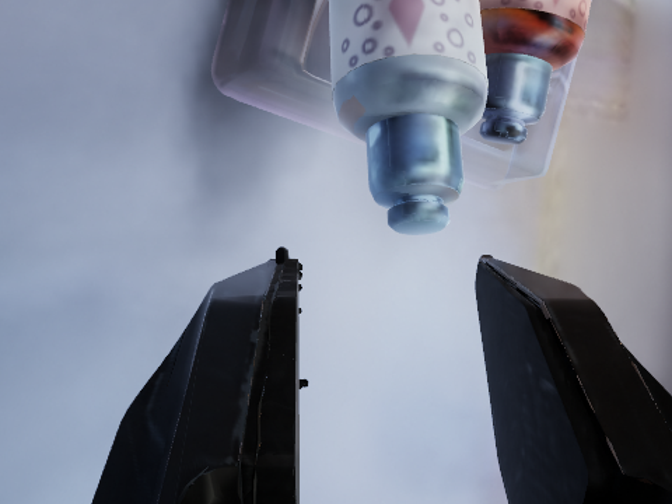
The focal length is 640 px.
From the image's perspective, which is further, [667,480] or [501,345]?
[501,345]

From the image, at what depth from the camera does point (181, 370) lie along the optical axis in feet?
0.240

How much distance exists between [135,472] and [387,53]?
0.077 m

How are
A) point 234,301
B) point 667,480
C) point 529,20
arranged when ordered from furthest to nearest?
point 529,20, point 234,301, point 667,480

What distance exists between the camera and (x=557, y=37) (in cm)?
14.1

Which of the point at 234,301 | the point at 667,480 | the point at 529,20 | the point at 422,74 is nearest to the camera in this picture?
the point at 667,480

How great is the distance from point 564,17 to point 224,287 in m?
0.103

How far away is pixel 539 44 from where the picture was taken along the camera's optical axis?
0.142 meters

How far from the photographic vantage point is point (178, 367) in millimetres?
74

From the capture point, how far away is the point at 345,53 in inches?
4.51

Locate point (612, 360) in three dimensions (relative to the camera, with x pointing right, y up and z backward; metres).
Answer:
(0.029, -0.011, -0.068)

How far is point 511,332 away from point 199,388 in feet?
0.136

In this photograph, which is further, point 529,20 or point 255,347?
point 529,20

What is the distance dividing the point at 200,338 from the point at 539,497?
41mm

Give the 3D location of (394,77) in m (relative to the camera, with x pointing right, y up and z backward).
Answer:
(0.010, 0.029, -0.108)

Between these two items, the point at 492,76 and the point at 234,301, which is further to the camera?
the point at 492,76

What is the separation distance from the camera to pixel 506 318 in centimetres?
8.6

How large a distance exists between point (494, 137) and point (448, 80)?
48 mm

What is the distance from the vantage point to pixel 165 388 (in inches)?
2.82

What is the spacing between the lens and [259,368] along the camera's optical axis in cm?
6.7

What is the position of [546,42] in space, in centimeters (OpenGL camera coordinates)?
(4.6, 4.6, -14.2)

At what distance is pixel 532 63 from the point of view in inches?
5.72

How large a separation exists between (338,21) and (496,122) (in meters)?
0.050
